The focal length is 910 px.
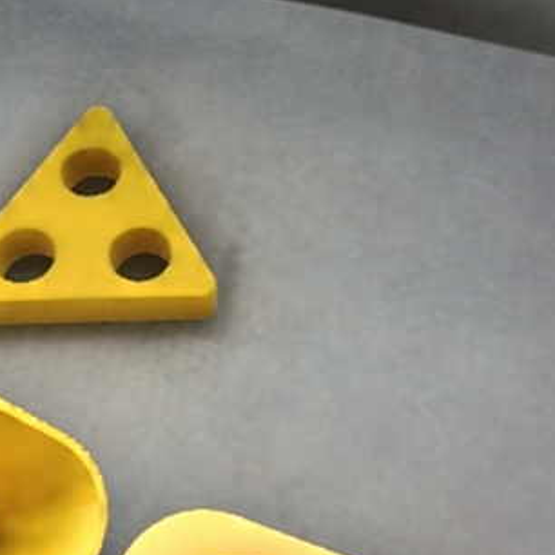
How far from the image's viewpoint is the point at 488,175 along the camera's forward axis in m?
0.197

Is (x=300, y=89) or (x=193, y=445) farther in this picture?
(x=300, y=89)

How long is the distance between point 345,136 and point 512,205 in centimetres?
3.8

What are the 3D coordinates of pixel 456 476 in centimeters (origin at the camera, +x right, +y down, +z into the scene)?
(3.2, 3.6, 16.4)

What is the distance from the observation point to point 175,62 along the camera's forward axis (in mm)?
209

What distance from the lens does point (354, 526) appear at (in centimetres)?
15.9

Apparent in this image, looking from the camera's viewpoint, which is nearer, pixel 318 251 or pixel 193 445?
pixel 193 445

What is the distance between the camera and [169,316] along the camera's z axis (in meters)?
0.175

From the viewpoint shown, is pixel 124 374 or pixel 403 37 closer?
pixel 124 374

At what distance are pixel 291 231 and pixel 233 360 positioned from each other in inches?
1.23

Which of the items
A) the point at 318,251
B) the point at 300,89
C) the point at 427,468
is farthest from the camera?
the point at 300,89

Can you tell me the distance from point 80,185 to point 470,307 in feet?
0.276

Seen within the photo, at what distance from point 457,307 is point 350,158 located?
0.041 m

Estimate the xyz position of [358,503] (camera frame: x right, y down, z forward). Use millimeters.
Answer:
(14, 40, 161)

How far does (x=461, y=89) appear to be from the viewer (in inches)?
8.22

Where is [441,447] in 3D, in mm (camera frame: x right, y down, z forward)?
(30, 31, 167)

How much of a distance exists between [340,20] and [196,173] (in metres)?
0.055

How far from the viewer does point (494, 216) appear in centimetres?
19.2

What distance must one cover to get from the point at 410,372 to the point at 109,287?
59 millimetres

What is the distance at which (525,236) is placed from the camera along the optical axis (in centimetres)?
19.0

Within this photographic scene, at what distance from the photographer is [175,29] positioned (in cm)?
21.4

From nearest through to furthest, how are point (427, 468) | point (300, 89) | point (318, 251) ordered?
point (427, 468) → point (318, 251) → point (300, 89)

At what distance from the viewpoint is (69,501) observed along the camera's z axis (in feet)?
0.445
